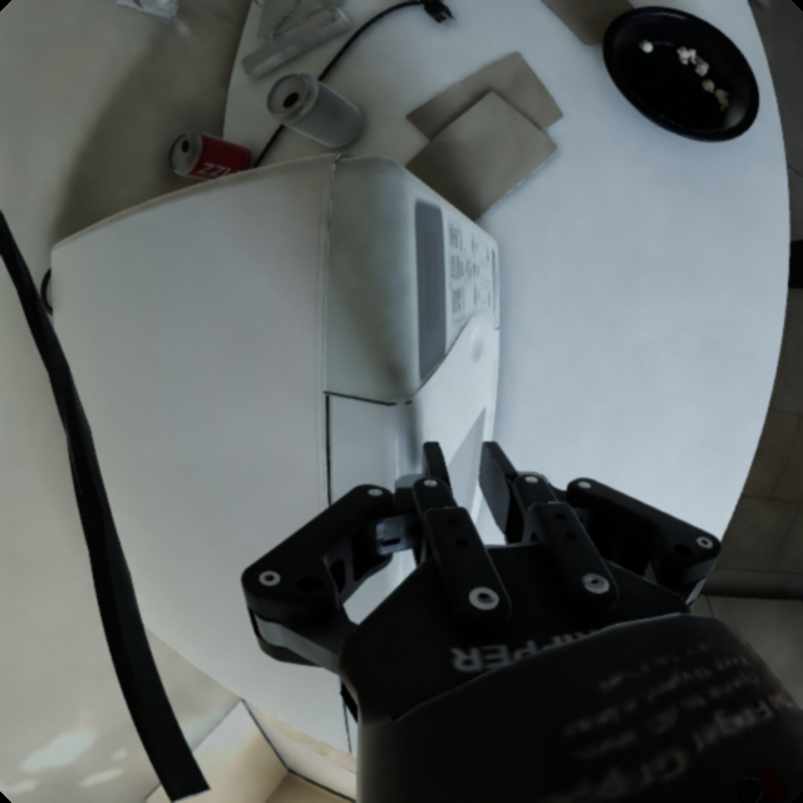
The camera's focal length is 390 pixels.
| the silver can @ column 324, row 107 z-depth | 33.1 centimetres |
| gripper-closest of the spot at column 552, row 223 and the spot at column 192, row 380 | the spot at column 192, row 380 |
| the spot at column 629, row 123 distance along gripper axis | 20.4 centimetres |
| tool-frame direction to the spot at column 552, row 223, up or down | up |
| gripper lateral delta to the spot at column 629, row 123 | right: 23.3 centimetres |
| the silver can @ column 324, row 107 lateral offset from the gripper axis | left: 10.1 centimetres |
